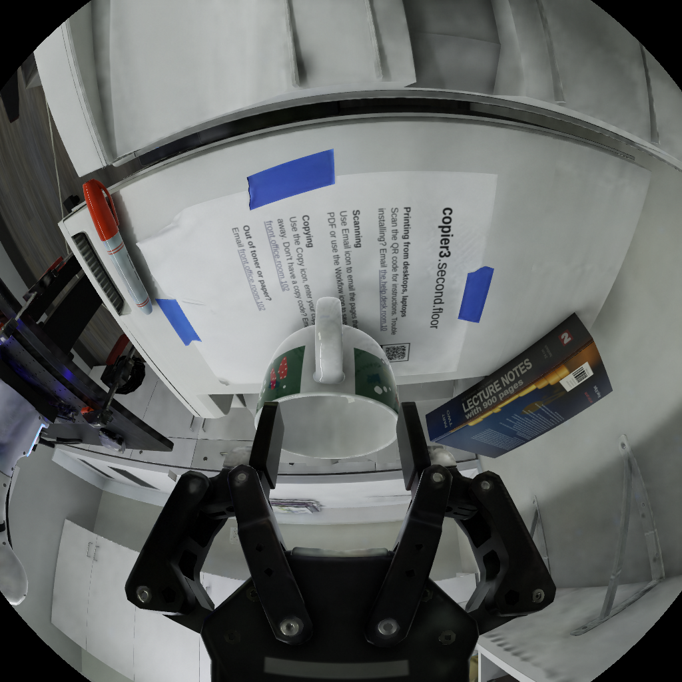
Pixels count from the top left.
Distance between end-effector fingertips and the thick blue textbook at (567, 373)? 28.1 centimeters
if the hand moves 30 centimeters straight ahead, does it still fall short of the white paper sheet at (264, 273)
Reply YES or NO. NO
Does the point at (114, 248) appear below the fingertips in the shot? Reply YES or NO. NO
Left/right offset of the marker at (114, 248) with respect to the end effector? left: 18.1 centimeters
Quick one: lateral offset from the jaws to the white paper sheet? left: 6.1 centimeters
